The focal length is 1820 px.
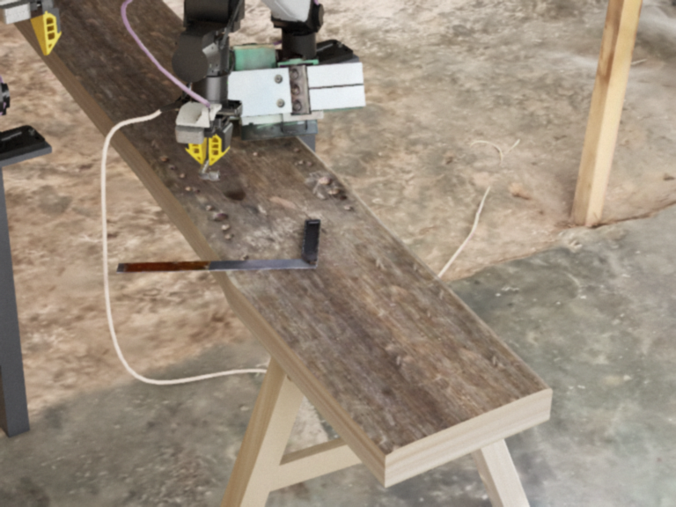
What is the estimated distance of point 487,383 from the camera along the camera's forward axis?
2472mm

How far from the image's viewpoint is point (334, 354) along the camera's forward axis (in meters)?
2.530

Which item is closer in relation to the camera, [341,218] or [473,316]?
[473,316]

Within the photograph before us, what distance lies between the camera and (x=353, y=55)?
332.8cm

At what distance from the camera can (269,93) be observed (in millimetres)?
2991

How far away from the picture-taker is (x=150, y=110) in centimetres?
315.0

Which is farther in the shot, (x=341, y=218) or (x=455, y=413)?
(x=341, y=218)

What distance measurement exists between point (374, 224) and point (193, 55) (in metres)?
0.399

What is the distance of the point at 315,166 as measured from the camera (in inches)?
117.45

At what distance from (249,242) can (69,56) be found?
0.742 metres

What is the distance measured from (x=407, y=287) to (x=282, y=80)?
1.651ft

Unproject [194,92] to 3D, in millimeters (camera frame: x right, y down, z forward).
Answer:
(-211, -236, 2670)

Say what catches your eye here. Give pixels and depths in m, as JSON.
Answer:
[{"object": "white power cord", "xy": [106, 306], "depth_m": 3.224}, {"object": "try square", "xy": [314, 235], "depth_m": 2.781}]

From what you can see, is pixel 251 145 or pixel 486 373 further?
pixel 251 145

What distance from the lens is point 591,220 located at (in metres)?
3.935

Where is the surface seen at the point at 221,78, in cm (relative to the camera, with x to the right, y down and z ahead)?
(-17.7, -26.5, 275.3)

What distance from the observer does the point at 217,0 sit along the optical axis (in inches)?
106.55

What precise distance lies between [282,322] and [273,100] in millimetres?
529
